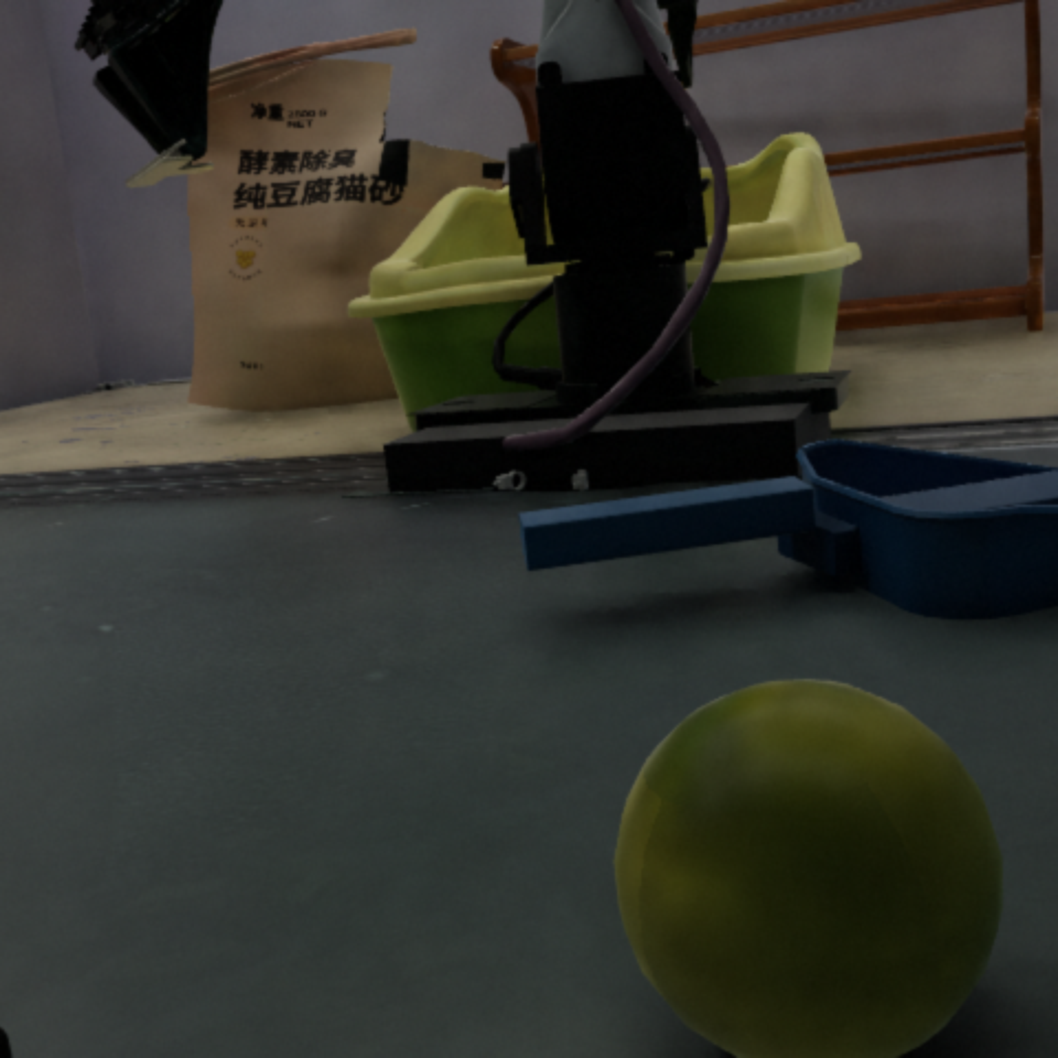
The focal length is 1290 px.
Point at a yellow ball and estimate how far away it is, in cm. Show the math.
Location: (732, 829)
Edge pixels: (614, 868), (1002, 868)
Size in pixels = 1002 − 614 = 388 px
True size ≈ 4.1 cm
Distance = focal length × true size ÷ size in pixels = 1290 × 4.1 ÷ 388 = 13.6 cm
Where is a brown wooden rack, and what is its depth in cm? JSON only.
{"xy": [719, 31], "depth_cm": 121.7}
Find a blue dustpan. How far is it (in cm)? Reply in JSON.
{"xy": [944, 552], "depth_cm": 30.8}
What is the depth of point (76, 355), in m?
1.600
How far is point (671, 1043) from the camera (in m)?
0.157
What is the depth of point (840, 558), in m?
0.340
